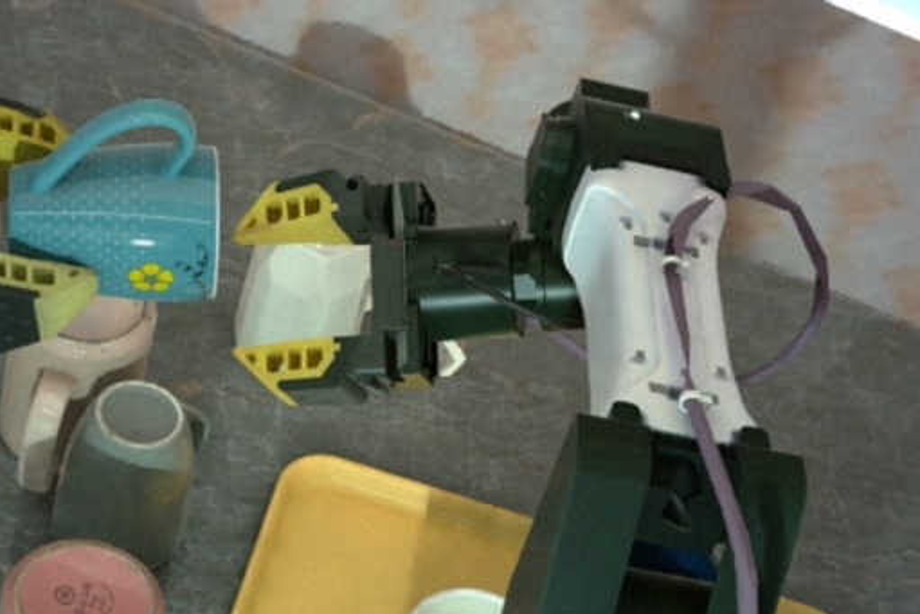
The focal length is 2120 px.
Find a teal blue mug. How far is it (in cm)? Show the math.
Pixel: (146, 209)
Endpoints: (9, 199), (219, 199)
Apparent size = 219 - 9 = 210 px
True size ≈ 10.3 cm
Depth = focal length × true size / apparent size = 2120 × 10.3 / 210 = 104.0 cm
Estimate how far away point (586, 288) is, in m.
0.93
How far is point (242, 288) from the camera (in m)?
1.46
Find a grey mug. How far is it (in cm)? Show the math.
Pixel: (150, 436)
Endpoints: (64, 454), (192, 486)
Apparent size = √((192 - 64)² + (486 - 454)²) = 132 px
True size ≈ 7.7 cm
Depth = focal length × true size / apparent size = 2120 × 7.7 / 132 = 123.7 cm
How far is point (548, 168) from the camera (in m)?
0.97
